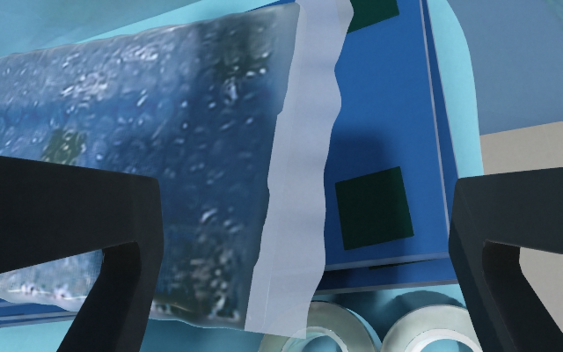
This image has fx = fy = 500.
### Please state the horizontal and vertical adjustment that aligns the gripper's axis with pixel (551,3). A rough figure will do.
right by 0.16 m, then up by 0.04 m

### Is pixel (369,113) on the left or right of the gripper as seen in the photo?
right

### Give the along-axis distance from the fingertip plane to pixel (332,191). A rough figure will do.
approximately 0.08 m

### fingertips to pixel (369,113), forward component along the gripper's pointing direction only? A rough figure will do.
approximately 0.09 m

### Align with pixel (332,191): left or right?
right

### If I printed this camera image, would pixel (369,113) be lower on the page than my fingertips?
no

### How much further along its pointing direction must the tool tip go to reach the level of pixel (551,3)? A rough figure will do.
approximately 0.23 m

